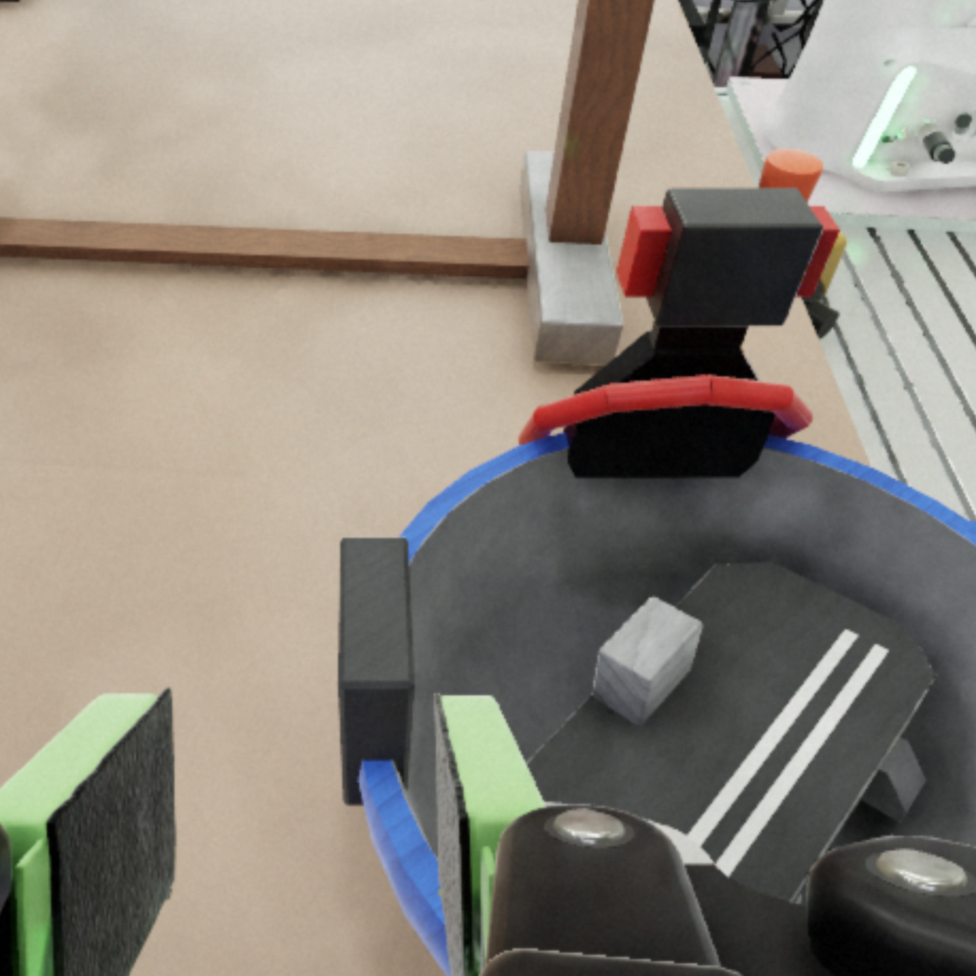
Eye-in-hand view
the red curved bar @ column 789, row 415 vs the rack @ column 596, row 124 gripper proximity: the red curved bar
forward fingertip travel left to the point at column 926, row 649: 5in
the point at column 120, row 279 along-axis offset from the fingertips: 13in
approach-axis distance from the fingertips to the point at column 672, row 479: 5in
the point at column 672, row 479 L-R distance from jaws: 3in right
sideways alignment to the point at column 926, row 649: 6in right
